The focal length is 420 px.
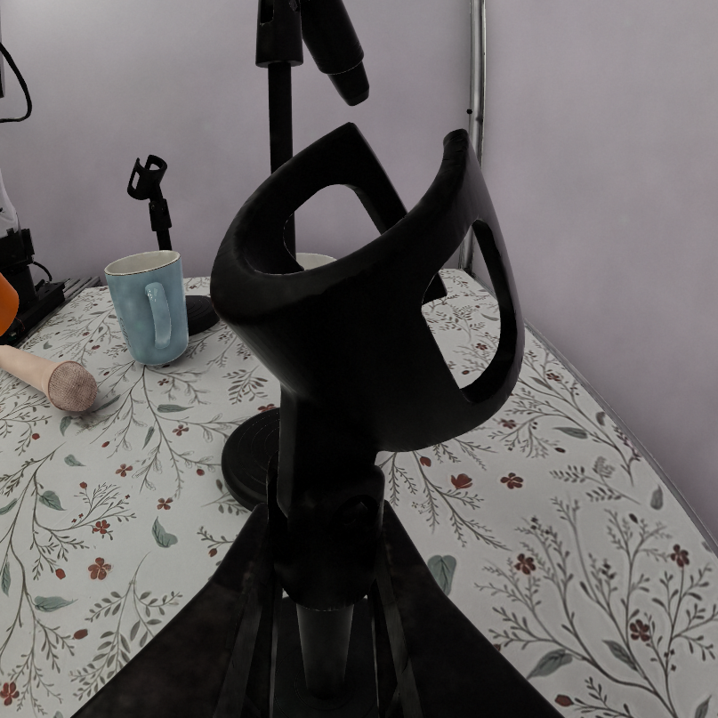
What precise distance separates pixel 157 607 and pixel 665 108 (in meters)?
0.53

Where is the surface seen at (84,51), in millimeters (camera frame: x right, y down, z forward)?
(-486, -567, 494)

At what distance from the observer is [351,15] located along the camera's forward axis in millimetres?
540

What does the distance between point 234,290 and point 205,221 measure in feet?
2.42

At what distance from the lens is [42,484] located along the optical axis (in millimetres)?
255

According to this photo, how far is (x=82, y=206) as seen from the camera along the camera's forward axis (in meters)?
0.64

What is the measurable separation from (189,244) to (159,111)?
0.845 feet

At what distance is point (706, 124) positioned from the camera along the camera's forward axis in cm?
21.3

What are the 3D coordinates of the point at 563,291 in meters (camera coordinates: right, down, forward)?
(0.256, -0.084, 0.475)

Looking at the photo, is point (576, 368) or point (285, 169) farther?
point (576, 368)

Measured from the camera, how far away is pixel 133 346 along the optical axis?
0.39 metres

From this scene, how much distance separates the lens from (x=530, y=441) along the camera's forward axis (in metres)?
0.33

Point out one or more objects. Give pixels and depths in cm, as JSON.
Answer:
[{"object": "light blue mug", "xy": [153, 285], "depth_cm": 35.0}, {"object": "light pink microphone", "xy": [71, 387], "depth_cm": 31.2}]

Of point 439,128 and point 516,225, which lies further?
point 439,128

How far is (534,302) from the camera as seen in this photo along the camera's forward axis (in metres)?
0.55

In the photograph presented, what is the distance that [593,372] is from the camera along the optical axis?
42.1cm

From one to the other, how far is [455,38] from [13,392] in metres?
0.85
